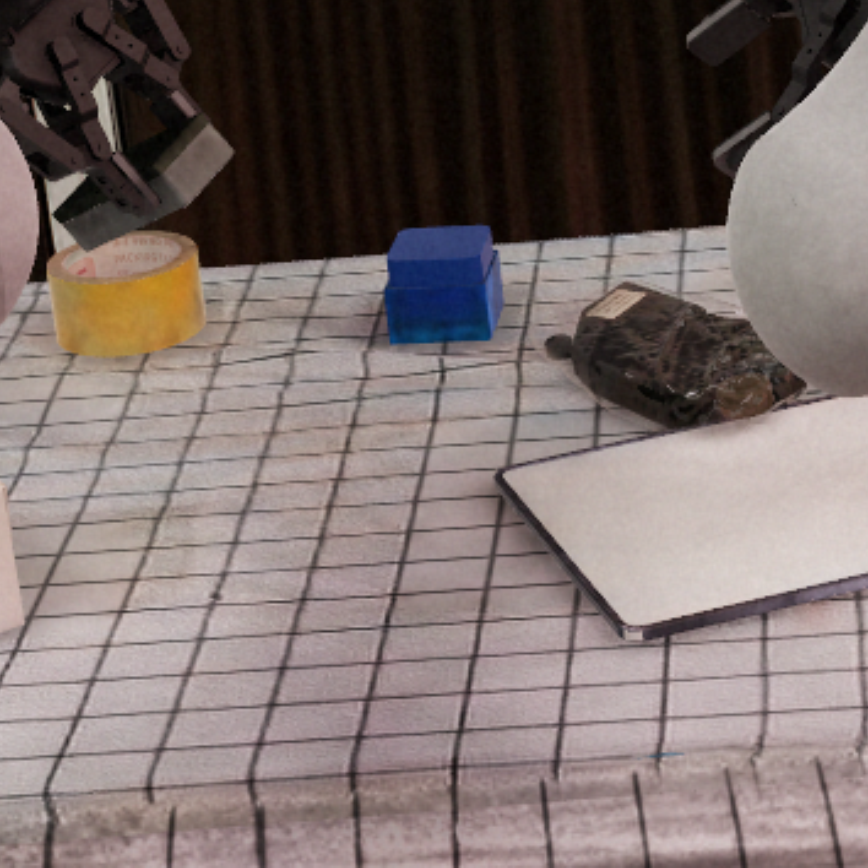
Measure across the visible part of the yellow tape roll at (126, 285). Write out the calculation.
Real size: about 9.3 cm
Edges: (51, 305), (201, 283)
Size in pixels = sqrt((201 - 51)^2 + (305 - 283)^2) = 152 px
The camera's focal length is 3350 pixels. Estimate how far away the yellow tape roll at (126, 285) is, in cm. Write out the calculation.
Distance from the camera = focal length * real size / size in pixels = 3350 * 9.3 / 152 = 205.0 cm
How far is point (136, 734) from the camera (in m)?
1.596
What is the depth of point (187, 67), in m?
2.534
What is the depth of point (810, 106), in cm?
111.2
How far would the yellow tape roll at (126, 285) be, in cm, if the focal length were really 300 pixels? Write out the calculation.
Distance from the camera = focal length * real size / size in pixels = 300 * 9.3 / 152 = 18.4 cm
